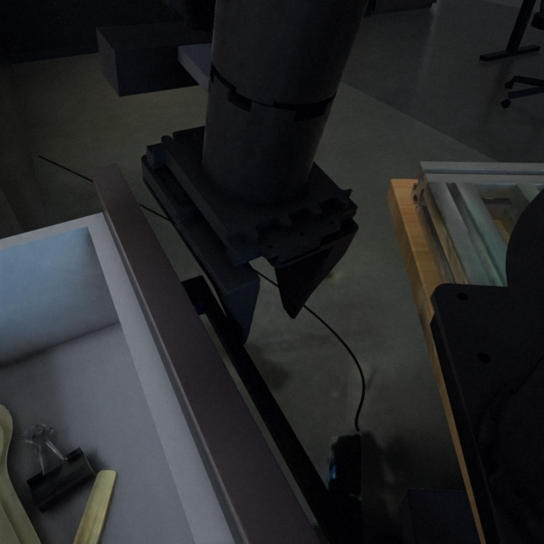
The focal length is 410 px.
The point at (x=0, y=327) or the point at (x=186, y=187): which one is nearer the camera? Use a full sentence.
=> Comparing the point at (x=0, y=327) with the point at (x=186, y=187), the nearer to the camera is the point at (x=186, y=187).
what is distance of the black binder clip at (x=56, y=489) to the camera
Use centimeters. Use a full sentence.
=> In camera coordinates, the black binder clip at (x=56, y=489) has a depth of 23.1 centimeters.
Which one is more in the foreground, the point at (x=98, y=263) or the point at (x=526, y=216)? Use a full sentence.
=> The point at (x=98, y=263) and the point at (x=526, y=216) differ in depth, and the closer of them is the point at (x=526, y=216).
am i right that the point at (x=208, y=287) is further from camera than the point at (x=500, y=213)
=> No.
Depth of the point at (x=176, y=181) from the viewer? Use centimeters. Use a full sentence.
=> The range from the camera to the point at (x=176, y=181) is 22.7 centimeters.
